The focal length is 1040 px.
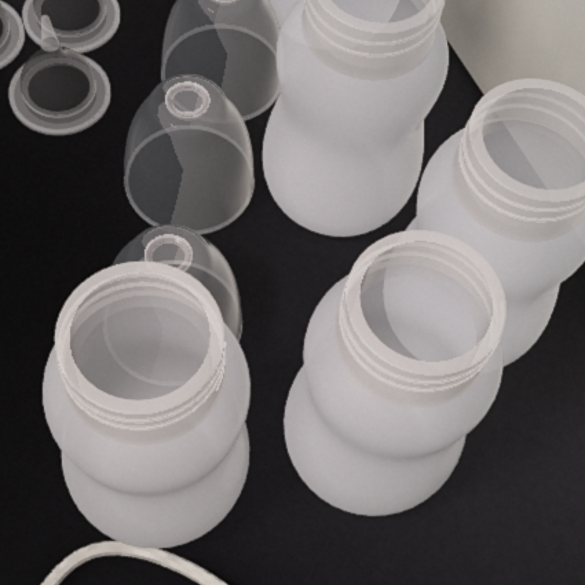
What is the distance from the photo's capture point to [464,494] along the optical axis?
1.050 feet

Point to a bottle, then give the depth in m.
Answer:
[376,423], 0.246 m

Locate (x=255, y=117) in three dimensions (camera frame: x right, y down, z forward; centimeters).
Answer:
(-1.3, -6.3, 37.8)

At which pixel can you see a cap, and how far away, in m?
(189, 168), 0.328 m

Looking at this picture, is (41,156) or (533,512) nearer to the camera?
(533,512)

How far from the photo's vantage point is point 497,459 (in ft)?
1.070

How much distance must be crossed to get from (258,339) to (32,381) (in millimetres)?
73

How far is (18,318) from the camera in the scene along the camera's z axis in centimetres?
33.6

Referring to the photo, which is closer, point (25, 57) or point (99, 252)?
point (99, 252)

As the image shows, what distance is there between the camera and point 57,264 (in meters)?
0.345

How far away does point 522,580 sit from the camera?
1.015 ft

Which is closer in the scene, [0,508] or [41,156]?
[0,508]

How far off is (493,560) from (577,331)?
85 mm

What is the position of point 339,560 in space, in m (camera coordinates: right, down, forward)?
(0.014, 0.080, 0.308)

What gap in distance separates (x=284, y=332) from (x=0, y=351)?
0.298 feet

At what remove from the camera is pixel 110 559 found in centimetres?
30.3

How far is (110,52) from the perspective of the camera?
1.269 ft

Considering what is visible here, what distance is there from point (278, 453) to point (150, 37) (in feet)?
0.552

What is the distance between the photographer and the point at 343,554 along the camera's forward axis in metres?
0.309
